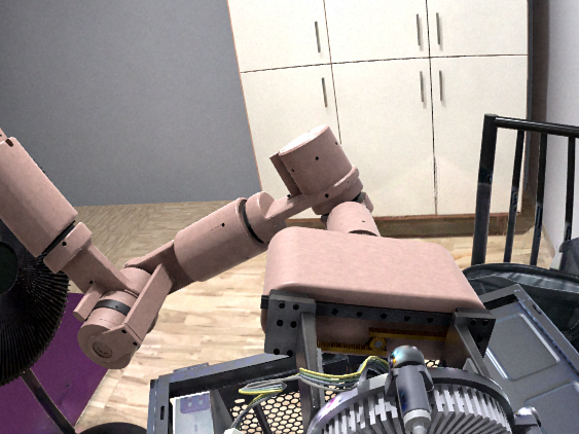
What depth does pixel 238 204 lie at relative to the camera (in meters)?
0.532

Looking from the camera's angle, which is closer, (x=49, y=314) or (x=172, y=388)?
(x=172, y=388)

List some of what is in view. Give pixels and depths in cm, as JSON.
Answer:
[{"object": "thin looped cable", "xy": [264, 392], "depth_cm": 17.5}]

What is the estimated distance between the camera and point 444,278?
0.318 m

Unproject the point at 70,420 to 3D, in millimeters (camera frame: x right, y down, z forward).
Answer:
(-859, 772, 1657)

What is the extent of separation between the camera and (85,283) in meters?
0.541

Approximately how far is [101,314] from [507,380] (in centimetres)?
41.8

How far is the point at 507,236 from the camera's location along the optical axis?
95.3 cm

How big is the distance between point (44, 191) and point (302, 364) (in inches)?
15.28

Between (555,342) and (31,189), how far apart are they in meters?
0.569

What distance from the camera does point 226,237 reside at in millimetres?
524

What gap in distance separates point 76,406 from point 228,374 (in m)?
1.545

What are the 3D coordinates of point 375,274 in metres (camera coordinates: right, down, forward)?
(0.056, 0.037, 0.313)

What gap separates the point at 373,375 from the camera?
29.9 cm

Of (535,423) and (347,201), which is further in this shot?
(347,201)

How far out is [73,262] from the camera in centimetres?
52.9

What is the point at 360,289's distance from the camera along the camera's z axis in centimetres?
29.1

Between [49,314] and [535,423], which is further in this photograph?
[49,314]
